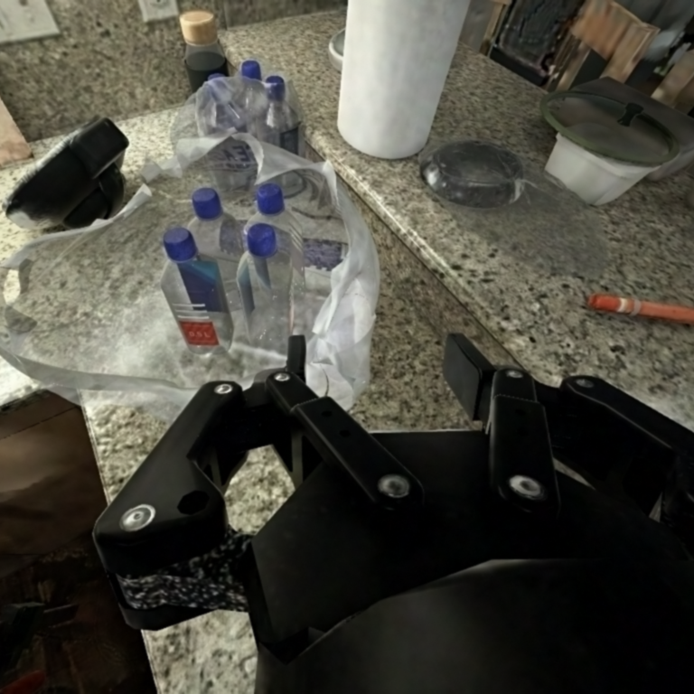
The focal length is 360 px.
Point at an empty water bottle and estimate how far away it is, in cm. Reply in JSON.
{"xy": [193, 293], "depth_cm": 38.6}
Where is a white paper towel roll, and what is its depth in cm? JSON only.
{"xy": [397, 76], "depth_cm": 45.5}
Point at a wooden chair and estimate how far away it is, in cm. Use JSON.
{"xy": [613, 33], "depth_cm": 66.6}
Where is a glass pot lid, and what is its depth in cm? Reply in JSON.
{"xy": [614, 134], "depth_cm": 46.2}
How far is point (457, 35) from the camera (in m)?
0.445
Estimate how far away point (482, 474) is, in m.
0.080
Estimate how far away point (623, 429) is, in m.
0.096
